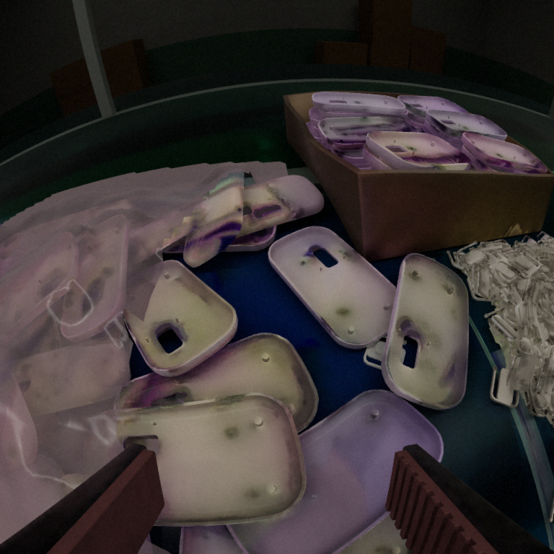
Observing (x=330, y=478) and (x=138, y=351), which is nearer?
(x=330, y=478)

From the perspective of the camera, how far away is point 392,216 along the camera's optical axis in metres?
0.155

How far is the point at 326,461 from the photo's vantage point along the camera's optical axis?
0.097 meters

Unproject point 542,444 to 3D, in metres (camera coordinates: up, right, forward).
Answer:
(-0.087, 0.138, 0.085)

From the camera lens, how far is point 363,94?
242 millimetres

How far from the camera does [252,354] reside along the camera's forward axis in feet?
0.420

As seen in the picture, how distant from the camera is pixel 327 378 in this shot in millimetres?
129

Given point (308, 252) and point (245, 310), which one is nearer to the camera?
point (245, 310)

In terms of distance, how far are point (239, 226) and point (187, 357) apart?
0.261ft

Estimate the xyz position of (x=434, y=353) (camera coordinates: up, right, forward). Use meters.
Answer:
(-0.038, 0.079, 0.126)

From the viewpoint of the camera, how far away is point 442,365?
12.2 cm

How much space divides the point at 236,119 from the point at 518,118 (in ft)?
2.223

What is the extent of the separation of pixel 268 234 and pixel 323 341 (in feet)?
0.285

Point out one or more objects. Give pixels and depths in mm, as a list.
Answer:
- loose white clip [503,397]: 105 mm
- loose plastic shell [358,294]: 157 mm

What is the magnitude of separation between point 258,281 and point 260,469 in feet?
0.351

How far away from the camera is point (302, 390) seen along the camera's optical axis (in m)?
0.115

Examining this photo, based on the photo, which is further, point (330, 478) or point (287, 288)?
point (287, 288)

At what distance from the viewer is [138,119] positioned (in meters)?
0.429
